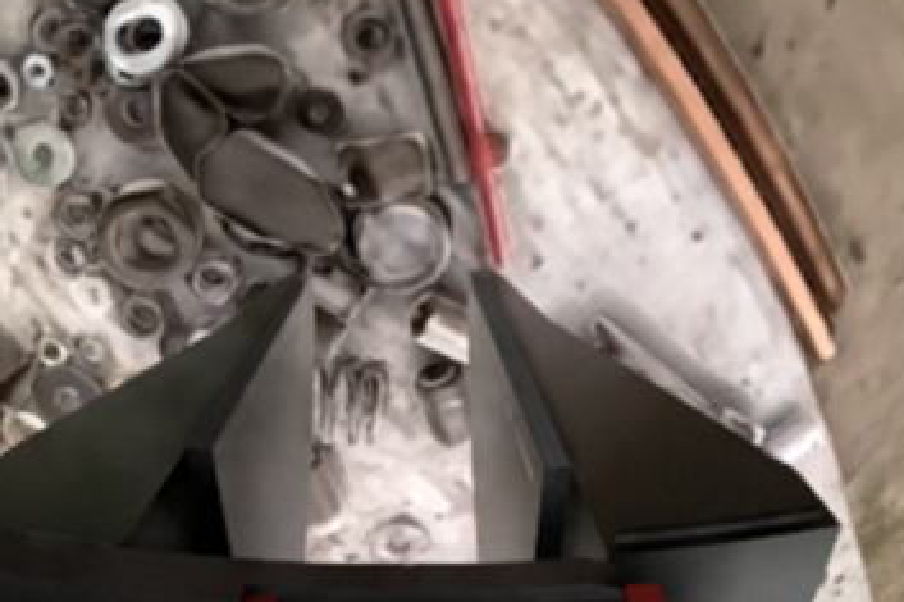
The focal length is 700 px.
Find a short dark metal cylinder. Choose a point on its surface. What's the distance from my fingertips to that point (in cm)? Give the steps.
Where the fingertips would meet: at (394, 338), depth ≈ 12.9 cm
Short dark metal cylinder: at (411, 167), depth ≈ 15.6 cm
Ahead = object depth - fingertip depth = 15.6 - 12.9 = 2.7 cm
Right of the fingertips ≈ 0.3 cm
Down from the fingertips ≈ -3.5 cm
Total distance = √(ahead² + right² + down²) = √(2.7² + 0.3² + (-3.5)²) = 4.4 cm
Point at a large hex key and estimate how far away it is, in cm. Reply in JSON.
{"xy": [661, 67], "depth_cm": 15.5}
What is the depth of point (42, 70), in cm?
15.4
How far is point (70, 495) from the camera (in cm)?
5.6
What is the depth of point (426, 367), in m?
0.189
